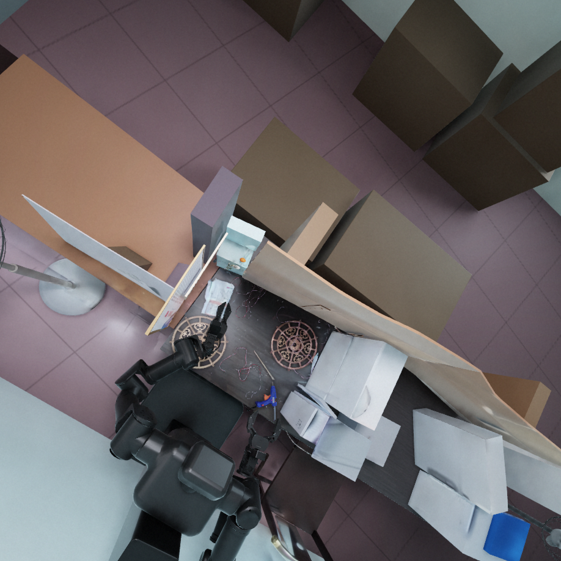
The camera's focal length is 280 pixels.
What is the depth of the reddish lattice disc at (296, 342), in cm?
159.1
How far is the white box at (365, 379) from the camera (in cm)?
112.3
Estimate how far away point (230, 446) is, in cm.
213.3
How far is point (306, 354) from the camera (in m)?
1.548
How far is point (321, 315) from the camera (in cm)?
131.8
